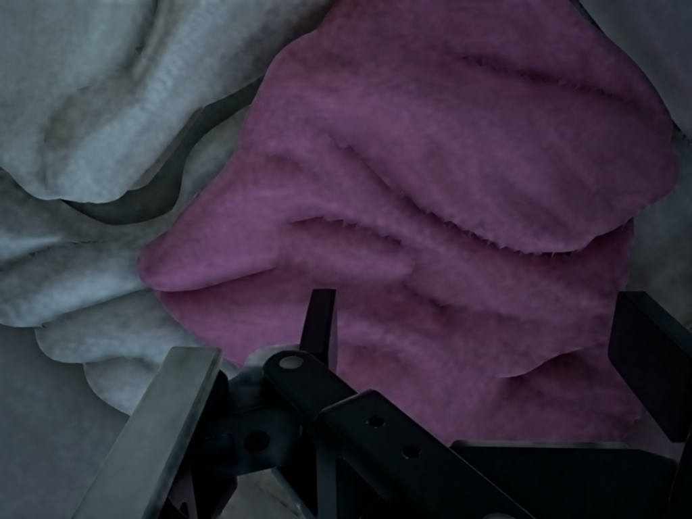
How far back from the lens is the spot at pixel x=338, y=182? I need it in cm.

~18.7 centimeters

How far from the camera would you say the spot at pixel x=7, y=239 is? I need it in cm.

~21.7 centimeters

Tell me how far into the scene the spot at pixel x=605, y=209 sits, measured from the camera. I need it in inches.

~7.5 inches

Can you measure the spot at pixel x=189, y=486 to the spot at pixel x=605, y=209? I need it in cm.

~15.8 centimeters

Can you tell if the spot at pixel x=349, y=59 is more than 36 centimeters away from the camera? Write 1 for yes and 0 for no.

0

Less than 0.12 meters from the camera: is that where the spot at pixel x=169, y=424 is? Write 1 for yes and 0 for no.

1

